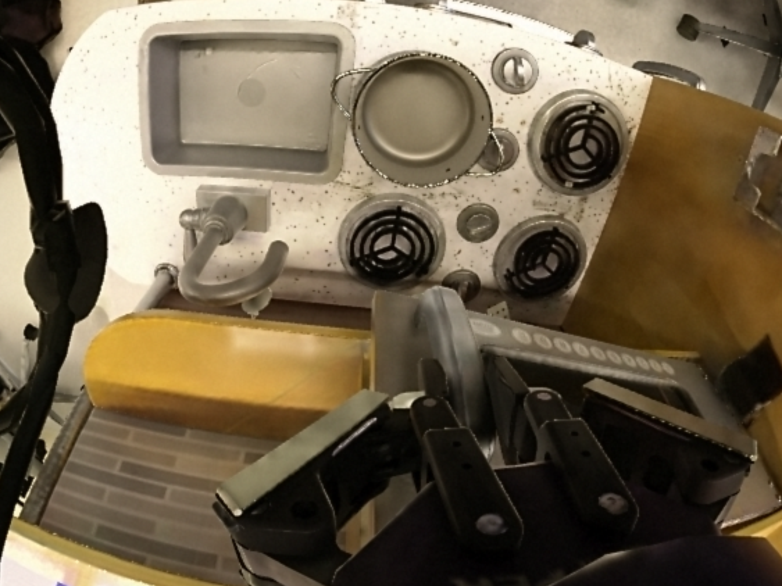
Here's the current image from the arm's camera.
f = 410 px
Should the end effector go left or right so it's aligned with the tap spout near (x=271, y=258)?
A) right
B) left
B) left

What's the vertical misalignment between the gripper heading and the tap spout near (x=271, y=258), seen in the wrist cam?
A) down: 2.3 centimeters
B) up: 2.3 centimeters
B) up: 2.3 centimeters

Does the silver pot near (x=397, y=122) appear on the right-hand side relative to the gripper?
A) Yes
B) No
B) No

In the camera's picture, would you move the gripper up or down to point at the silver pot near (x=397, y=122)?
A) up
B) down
A) up

